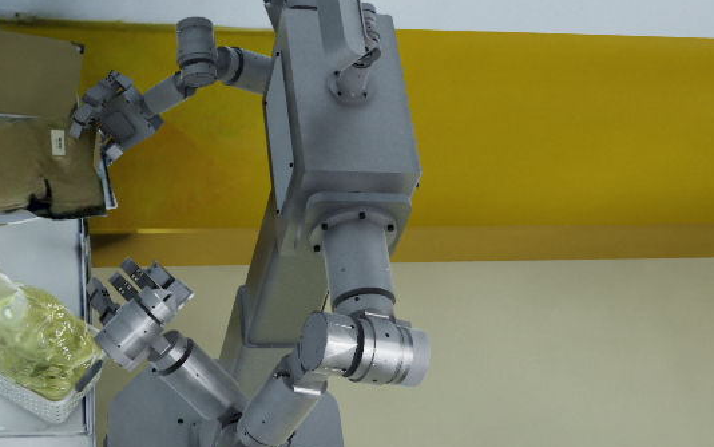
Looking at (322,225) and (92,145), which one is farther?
(92,145)

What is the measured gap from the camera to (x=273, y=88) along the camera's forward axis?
211.4 centimetres

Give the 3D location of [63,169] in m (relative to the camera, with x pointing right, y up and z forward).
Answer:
(-0.524, 0.097, 2.358)

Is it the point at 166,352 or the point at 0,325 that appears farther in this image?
the point at 0,325

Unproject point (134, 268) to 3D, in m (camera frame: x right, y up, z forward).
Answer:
(-0.379, -0.076, 2.249)

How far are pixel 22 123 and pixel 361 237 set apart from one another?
81.8 cm

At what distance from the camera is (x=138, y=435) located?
3013 millimetres

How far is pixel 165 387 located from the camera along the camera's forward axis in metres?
3.10

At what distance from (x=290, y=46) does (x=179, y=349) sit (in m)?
0.49

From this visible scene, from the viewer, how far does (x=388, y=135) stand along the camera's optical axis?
195.8 centimetres

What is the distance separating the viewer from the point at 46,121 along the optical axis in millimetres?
2416

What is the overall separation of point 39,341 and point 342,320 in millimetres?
547

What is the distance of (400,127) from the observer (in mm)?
1972

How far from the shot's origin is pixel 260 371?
8.384ft

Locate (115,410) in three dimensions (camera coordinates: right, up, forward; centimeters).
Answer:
(-55.6, -43.0, 303.7)

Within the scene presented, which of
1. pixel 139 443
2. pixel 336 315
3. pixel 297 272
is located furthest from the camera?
pixel 139 443

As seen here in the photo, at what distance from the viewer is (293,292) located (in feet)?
7.70

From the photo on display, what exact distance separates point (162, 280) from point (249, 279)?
1.093ft

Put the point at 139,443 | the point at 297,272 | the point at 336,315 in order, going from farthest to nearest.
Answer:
the point at 139,443 > the point at 297,272 > the point at 336,315

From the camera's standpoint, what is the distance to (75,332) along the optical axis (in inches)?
83.84

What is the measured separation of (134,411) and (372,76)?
52.47 inches

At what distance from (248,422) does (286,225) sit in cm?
30.7

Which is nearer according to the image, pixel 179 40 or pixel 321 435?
pixel 179 40
